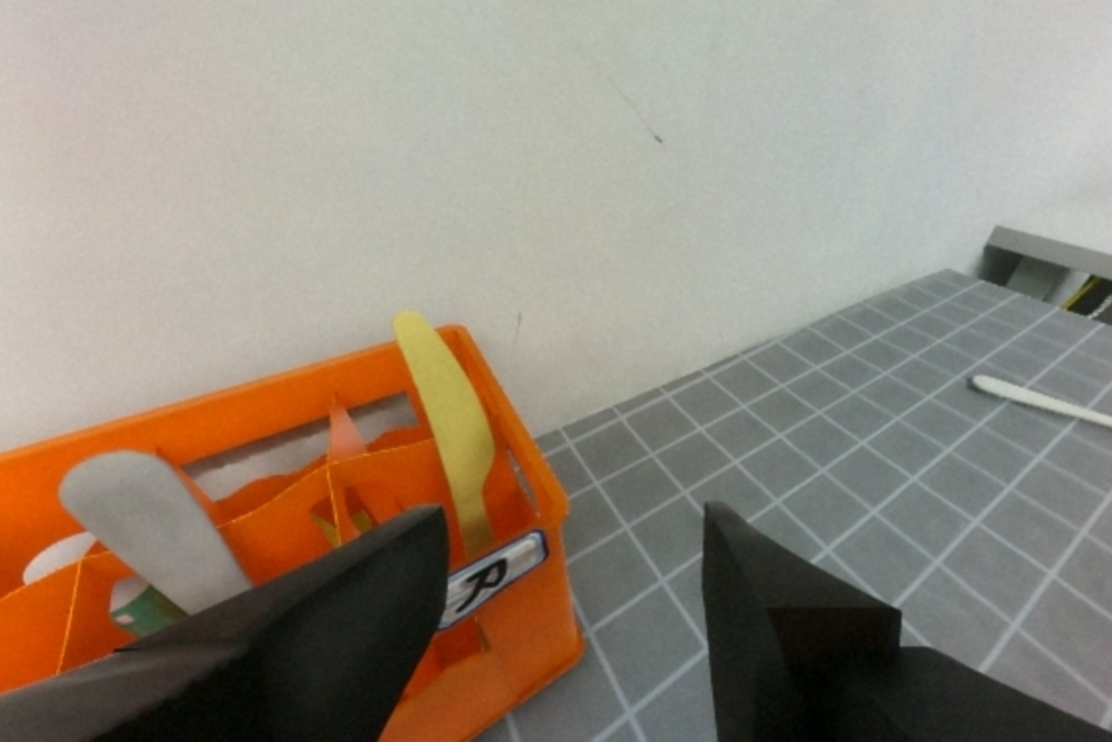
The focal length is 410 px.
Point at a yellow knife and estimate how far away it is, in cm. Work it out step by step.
Location: (466, 433)
Edges: (434, 434), (486, 418)
Size in pixels = √((486 - 434)² + (434 - 418)²) = 54 px
Real size ≈ 2.1 cm
Distance = focal length × real size / size in pixels = 410 × 2.1 / 54 = 15.9 cm
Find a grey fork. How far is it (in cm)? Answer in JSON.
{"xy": [129, 499], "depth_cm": 12.0}
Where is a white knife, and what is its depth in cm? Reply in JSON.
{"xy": [1058, 406], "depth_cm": 33.7}
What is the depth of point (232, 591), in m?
0.139
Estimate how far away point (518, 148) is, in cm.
22.1
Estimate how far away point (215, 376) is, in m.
0.203
